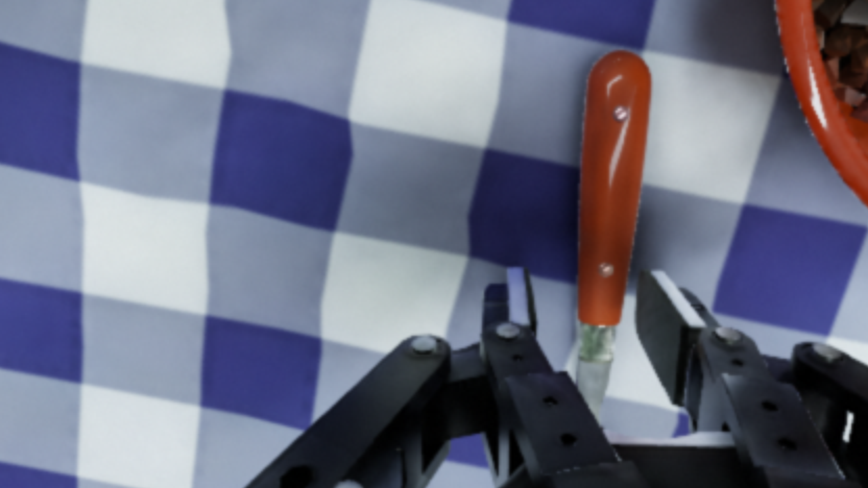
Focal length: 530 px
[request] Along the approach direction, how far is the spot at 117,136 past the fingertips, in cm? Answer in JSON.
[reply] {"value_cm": 2.2}
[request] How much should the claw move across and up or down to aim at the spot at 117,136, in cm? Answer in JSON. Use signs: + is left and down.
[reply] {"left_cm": 15.3, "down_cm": -4.7}
